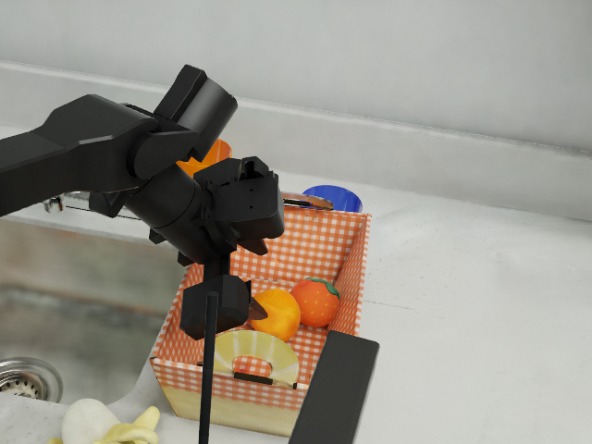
i need the depth for the long black rod at (206,371)
a: 30.2cm
b: 58.5cm
a
What's the range from the camera to the surface at (531,263)?
a: 309.4cm
b: 51.4cm
c: 170.1cm
d: 93.5cm
d
Which one's nearer, the surface at (69,421) or the surface at (568,9)?
a: the surface at (568,9)
b: the surface at (69,421)
b
What's the distance from my viewpoint to the surface at (590,125)?
a: 48.4cm
b: 96.4cm
b
Estimate how far from the lens the surface at (56,316) is.
a: 58.7cm
b: 98.5cm
c: 165.2cm
b
In this image, is the surface at (505,40) over 200cm away from the camera?
a: No
b: Yes
a
Say the depth of the surface at (511,17).
a: 89.8cm
b: 361.8cm
c: 180.2cm
a
How far from the long black rod at (206,371) is the surface at (590,125)?
a: 361.7cm
b: 81.6cm
c: 171.8cm
b
